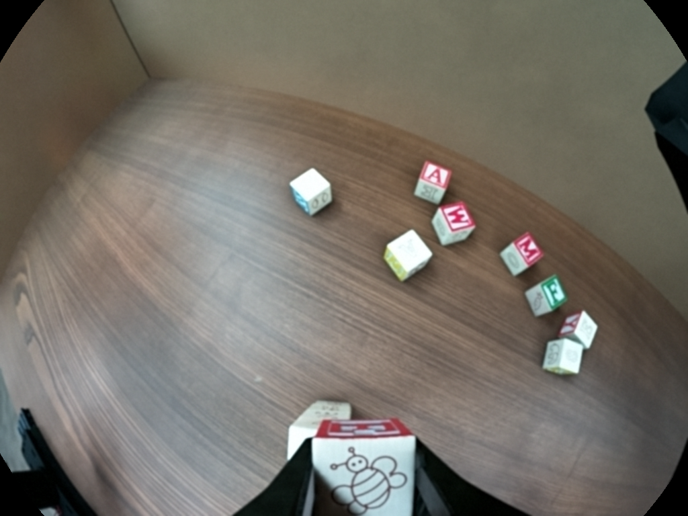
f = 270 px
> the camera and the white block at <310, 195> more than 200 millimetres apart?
Yep.
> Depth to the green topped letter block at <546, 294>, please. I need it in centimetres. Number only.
22.1
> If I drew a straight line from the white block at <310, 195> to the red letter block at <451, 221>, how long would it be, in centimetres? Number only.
14.2
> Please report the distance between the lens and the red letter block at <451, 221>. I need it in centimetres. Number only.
25.4
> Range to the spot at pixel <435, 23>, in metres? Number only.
0.190
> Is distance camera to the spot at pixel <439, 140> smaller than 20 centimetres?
Nope.
